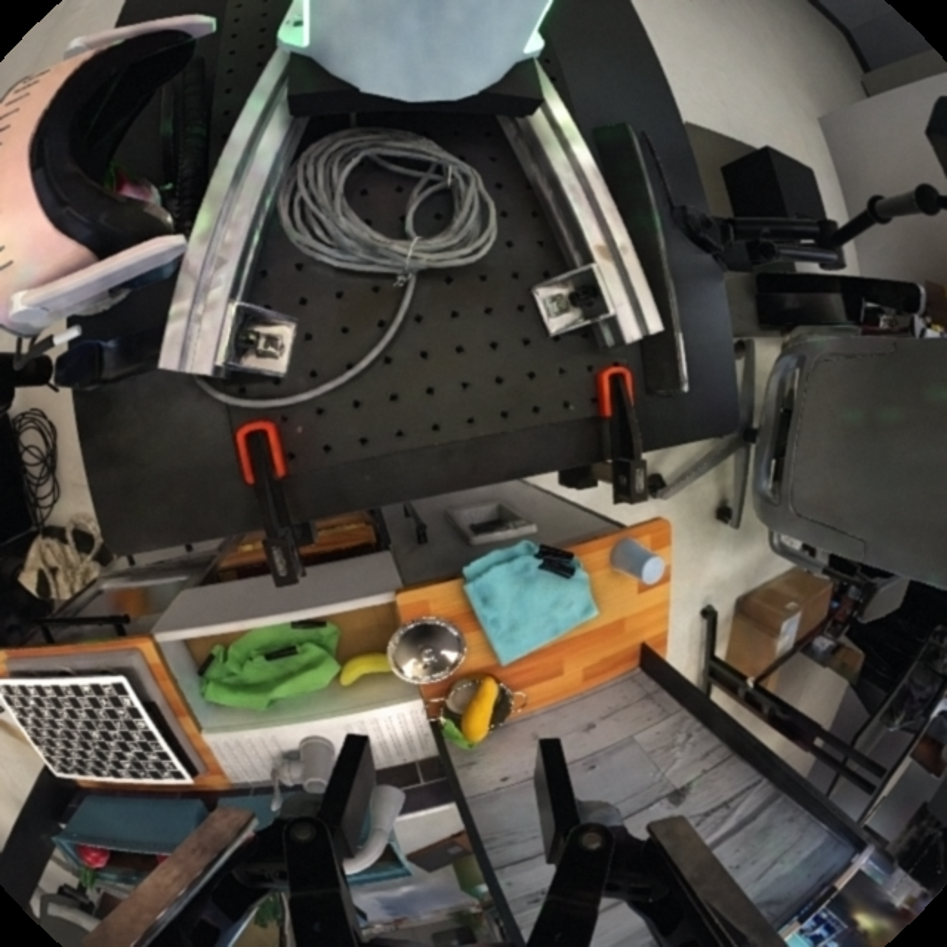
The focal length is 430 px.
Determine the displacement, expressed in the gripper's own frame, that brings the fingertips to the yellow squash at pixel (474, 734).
7 mm right; 292 mm down; 318 mm forward
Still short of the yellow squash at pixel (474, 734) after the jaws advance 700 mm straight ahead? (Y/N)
N
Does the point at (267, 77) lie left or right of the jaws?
left
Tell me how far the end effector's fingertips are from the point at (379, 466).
roughly 212 mm
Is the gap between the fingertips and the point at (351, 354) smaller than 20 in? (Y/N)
Y
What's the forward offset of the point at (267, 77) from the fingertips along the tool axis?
roughly 113 mm
